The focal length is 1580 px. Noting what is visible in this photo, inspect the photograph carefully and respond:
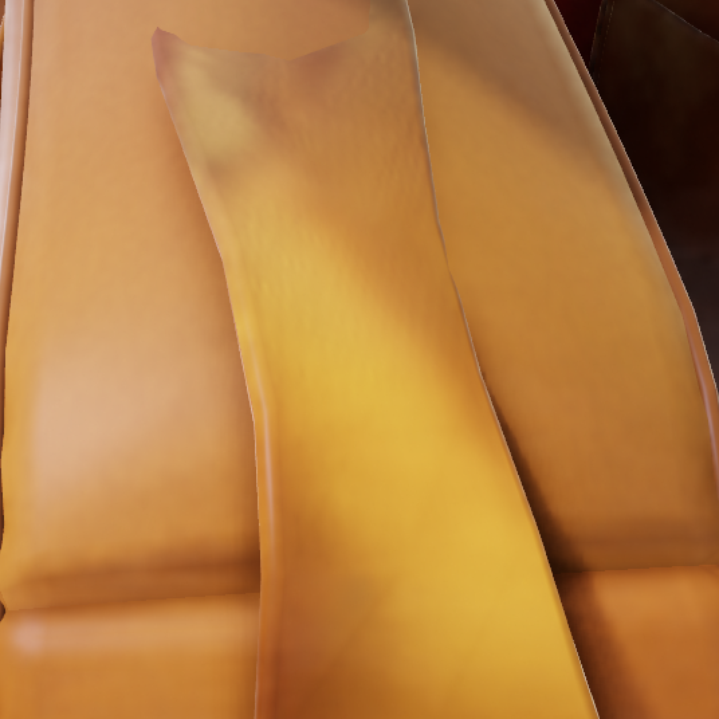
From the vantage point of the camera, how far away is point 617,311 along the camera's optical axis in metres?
0.15

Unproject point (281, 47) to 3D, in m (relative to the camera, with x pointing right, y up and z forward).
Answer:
(-0.009, 0.035, 0.181)

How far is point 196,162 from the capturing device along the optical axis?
15.8 centimetres

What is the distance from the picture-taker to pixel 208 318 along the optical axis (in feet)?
0.49

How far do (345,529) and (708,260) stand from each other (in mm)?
221

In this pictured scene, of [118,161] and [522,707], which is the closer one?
[522,707]

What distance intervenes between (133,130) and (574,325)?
0.06 meters

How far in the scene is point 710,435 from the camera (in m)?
0.15

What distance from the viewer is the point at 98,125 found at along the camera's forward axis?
0.18 m

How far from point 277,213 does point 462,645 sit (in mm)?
46

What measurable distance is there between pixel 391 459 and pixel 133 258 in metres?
0.04

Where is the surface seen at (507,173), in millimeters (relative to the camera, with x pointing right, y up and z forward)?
(16, 19, 167)

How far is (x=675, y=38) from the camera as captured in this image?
0.33m

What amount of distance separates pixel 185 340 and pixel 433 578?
36mm

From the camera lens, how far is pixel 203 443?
14.5 cm

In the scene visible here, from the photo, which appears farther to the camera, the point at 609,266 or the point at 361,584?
the point at 609,266

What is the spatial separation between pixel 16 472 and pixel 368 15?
7.3 centimetres

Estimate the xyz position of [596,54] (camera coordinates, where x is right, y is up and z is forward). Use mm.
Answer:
(52, 67, 353)

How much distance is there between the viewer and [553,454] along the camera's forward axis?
0.479ft

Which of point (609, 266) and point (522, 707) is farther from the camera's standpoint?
point (609, 266)

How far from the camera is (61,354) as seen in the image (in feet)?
0.49
